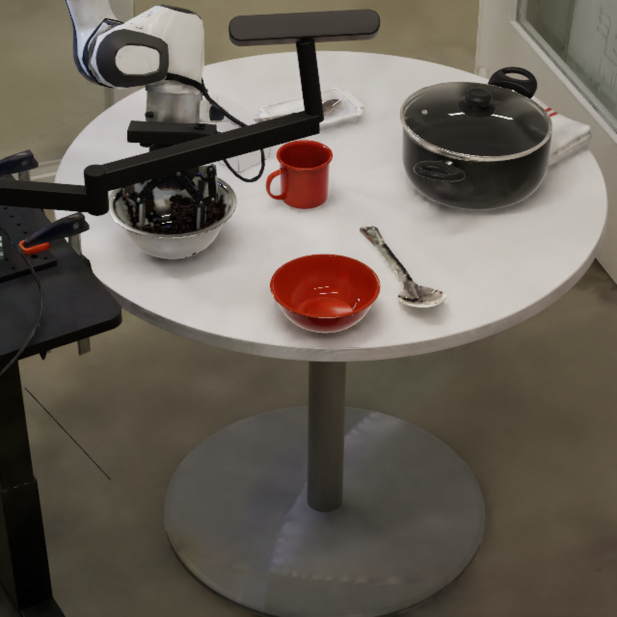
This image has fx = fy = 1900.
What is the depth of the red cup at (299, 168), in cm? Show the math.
Actual span ≈ 11.5 cm
Opposite edges: (295, 208), (302, 139)
Apparent span = sqrt((302 - 295)^2 + (208 - 139)^2) = 69 px
Distance = focal length * actual span / apparent span = 1900 * 11.5 / 69 = 316.7 cm
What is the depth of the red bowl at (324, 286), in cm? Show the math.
Actual span ≈ 15.8 cm
Opposite edges: (271, 293), (378, 293)
Apparent span = 378 - 271 = 107 px
Distance = focal length * actual span / apparent span = 1900 * 15.8 / 107 = 280.6 cm
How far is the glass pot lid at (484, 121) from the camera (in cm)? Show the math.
Actual span ≈ 24.7 cm
Opposite edges: (401, 121), (550, 121)
Apparent span = 550 - 401 = 149 px
Distance = focal length * actual span / apparent span = 1900 * 24.7 / 149 = 315.0 cm
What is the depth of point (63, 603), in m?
3.382
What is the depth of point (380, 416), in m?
3.788
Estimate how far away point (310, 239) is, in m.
3.017
